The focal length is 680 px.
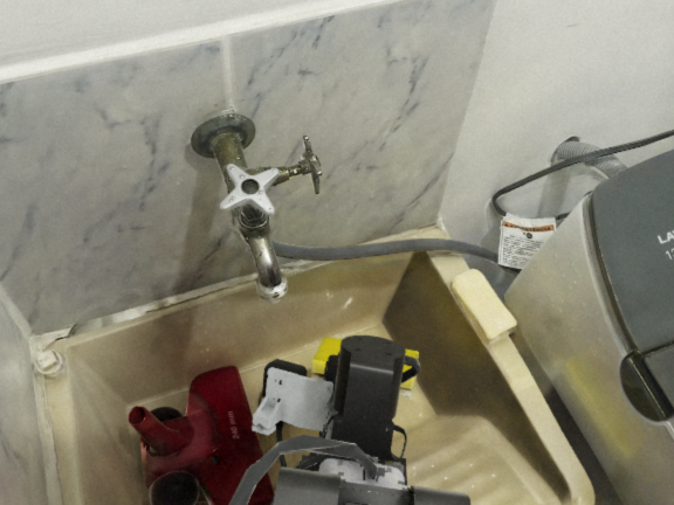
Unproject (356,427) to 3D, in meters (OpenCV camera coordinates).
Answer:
(0.016, 0.144, 0.561)

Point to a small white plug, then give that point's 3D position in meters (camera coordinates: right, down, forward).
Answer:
[47, 359], at (-0.307, 0.114, 0.719)

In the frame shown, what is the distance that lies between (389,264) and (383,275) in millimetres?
23

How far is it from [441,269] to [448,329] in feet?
0.251

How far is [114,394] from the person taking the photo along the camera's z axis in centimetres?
88.1

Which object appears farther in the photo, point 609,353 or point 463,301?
point 463,301

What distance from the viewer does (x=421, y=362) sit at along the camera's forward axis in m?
0.936

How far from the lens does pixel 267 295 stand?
557 millimetres

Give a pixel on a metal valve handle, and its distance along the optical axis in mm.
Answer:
[309, 166], 585 mm

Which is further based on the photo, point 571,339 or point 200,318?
point 200,318

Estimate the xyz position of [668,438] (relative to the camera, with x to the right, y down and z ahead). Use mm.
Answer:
(307, 173, 636)

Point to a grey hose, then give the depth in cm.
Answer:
(399, 244), 80.5 cm

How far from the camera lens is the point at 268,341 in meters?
0.939

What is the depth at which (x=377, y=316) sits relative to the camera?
39.56 inches

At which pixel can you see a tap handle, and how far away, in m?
[247,187], 0.507 m

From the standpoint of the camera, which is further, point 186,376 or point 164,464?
point 186,376

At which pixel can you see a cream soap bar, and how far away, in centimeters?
(486,323), 78.4 centimeters

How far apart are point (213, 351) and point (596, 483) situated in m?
0.491

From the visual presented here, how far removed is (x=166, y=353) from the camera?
85.7 cm

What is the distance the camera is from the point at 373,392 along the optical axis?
553mm

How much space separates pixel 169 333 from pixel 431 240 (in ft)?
1.104

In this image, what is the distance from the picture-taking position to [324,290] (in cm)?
88.7
